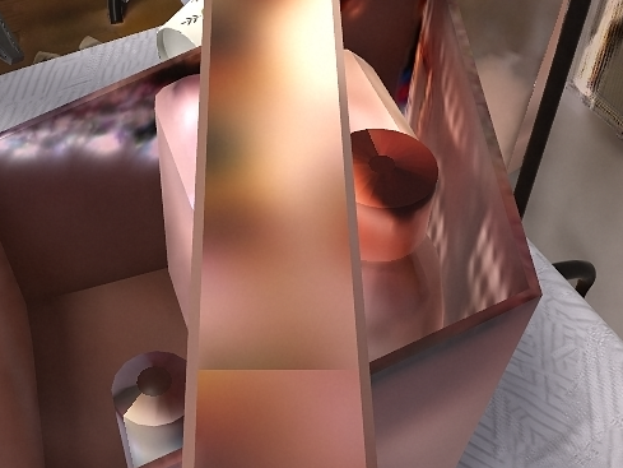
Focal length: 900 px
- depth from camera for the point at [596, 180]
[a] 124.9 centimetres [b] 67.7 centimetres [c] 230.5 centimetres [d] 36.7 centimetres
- a
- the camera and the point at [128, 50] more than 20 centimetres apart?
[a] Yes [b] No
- a
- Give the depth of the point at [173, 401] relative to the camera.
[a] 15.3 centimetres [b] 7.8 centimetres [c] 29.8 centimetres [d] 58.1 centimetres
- c
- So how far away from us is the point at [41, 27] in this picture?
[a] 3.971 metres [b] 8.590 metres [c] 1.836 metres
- c
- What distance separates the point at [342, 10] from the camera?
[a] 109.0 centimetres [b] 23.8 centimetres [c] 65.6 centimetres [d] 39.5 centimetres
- d
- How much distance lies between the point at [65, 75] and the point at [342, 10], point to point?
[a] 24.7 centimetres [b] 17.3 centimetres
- a
